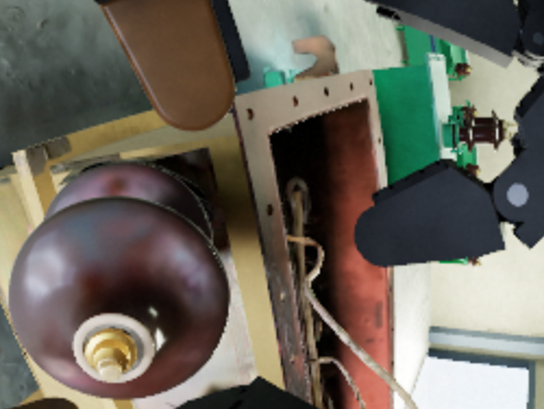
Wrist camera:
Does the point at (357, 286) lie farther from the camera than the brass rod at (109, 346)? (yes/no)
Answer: yes
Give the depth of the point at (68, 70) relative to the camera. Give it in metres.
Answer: I'd estimate 1.137 metres.
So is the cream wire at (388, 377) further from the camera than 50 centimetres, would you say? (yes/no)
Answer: no
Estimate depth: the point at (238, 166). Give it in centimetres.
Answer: Estimated at 46.6 centimetres.
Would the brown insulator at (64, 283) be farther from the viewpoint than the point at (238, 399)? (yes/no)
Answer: yes
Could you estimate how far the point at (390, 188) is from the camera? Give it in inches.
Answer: Its depth is about 3.6 inches.
